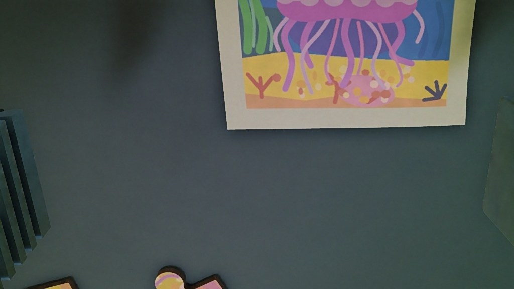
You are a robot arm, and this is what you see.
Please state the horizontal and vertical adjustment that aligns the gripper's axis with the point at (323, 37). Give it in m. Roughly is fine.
Right by 0.02 metres, then up by 0.01 metres
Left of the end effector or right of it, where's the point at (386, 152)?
Right
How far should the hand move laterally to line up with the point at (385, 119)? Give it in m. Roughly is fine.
Right by 0.04 metres
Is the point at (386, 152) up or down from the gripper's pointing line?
Down
